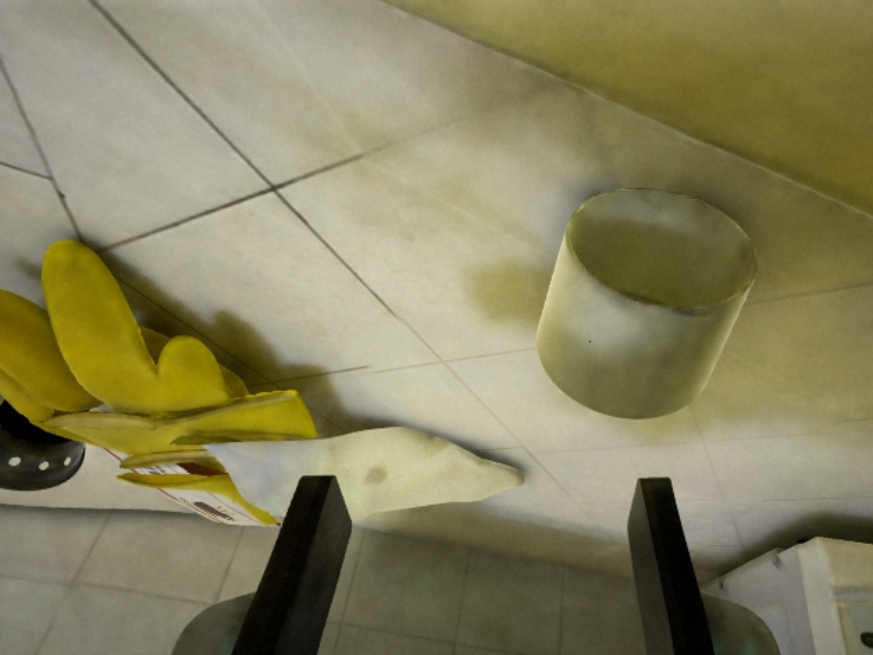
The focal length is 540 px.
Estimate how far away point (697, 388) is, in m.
0.174
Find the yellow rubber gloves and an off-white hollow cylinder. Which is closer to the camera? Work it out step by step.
Yellow rubber gloves: at (166, 402), depth ≈ 24.7 cm
Off-white hollow cylinder: at (634, 288), depth ≈ 20.6 cm
Comparison: 20.6 < 24.7
Answer: off-white hollow cylinder
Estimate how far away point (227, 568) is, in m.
0.495
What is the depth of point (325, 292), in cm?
23.2
